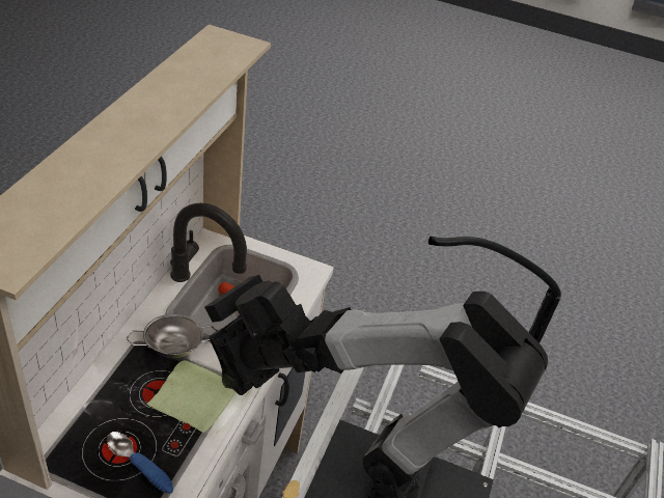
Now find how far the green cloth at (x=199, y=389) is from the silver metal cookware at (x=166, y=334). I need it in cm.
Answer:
About 14 centimetres.
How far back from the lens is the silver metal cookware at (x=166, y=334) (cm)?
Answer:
Maybe 132 centimetres.
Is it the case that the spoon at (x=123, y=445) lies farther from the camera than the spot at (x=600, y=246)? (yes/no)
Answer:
no
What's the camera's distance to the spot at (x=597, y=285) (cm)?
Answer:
The camera is 252 centimetres from the spot at (x=597, y=285).
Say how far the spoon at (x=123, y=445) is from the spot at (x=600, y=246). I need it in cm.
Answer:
Somewhere around 200 centimetres.
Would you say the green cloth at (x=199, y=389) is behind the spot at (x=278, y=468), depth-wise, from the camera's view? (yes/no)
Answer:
no
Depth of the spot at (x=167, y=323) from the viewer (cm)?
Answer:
Around 132 centimetres.
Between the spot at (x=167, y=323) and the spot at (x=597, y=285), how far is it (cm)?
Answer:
It's about 167 centimetres.
